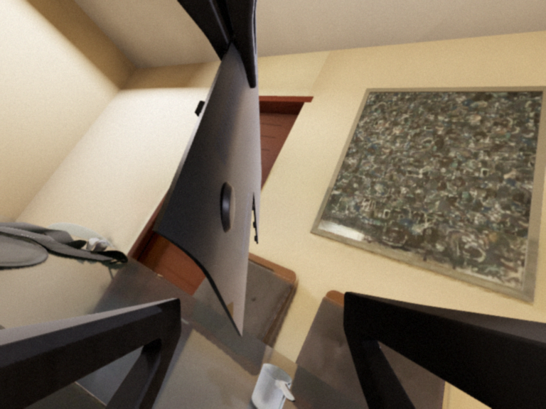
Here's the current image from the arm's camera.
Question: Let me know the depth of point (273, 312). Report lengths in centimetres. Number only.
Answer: 92.4

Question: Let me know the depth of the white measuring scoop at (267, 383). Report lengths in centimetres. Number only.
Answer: 32.6

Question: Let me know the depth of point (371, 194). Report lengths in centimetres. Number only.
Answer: 112.4

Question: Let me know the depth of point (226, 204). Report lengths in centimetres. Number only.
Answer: 6.3

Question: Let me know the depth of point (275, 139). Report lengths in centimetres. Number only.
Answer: 171.8

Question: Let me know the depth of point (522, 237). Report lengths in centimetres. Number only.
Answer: 84.4

